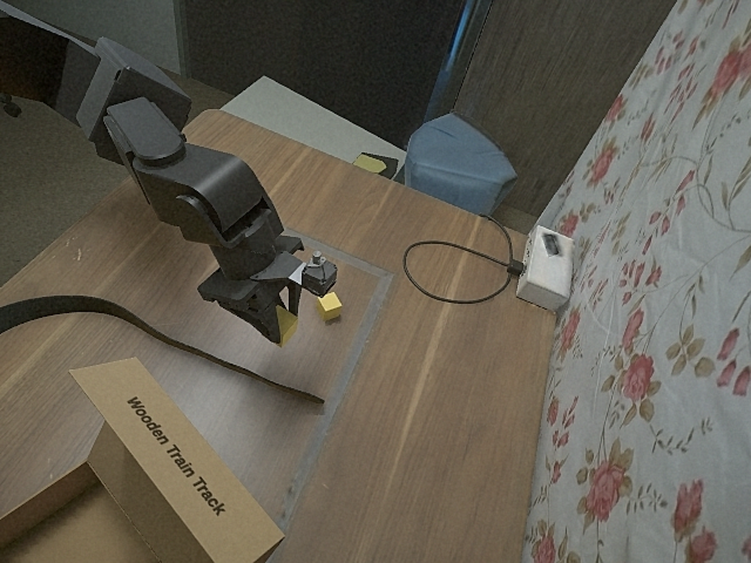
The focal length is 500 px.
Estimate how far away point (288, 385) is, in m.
0.65
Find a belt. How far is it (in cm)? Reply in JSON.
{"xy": [59, 303], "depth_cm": 63.8}
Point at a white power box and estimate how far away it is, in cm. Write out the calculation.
Position in the image: (553, 251)
Edges: (524, 264), (572, 273)
Size in the image = sqrt((572 - 524)^2 + (273 - 264)^2) = 49 px
True size ≈ 7.6 cm
Distance = focal length * true size / size in the image = 500 * 7.6 / 49 = 77.6 cm
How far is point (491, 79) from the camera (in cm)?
194.3
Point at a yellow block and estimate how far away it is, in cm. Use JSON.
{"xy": [291, 320], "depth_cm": 56.6}
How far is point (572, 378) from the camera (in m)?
0.65
